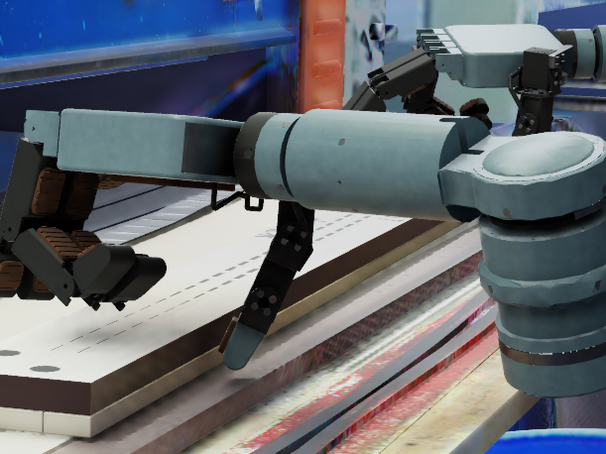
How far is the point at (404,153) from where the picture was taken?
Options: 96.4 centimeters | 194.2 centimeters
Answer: 96.4 centimeters
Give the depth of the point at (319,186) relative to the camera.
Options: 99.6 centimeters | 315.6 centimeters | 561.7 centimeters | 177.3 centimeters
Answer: 99.6 centimeters
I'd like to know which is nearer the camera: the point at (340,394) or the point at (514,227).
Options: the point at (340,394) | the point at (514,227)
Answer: the point at (514,227)
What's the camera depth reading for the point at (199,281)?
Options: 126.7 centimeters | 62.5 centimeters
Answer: 126.7 centimeters
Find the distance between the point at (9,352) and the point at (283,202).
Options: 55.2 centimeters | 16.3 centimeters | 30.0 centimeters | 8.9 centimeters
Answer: 16.3 centimeters
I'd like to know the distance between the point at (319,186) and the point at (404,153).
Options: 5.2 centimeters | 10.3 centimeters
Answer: 5.2 centimeters
